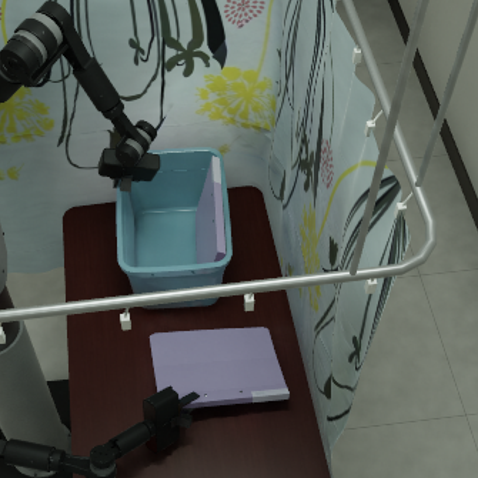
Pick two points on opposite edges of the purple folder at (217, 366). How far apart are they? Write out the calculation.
Actual size ~ 31.8 cm
Edges: (154, 371), (278, 363)
Apparent size = sqrt((278 - 154)**2 + (371 - 363)**2) = 124 px
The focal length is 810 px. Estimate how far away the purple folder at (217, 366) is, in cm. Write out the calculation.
Distance = focal length * actual size / apparent size = 810 * 31.8 / 124 = 207.7 cm
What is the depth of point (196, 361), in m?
2.065
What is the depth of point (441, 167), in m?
3.450
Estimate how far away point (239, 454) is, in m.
1.976
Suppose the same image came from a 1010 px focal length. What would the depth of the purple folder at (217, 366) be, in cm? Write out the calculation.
Distance = focal length * actual size / apparent size = 1010 * 31.8 / 124 = 259.0 cm
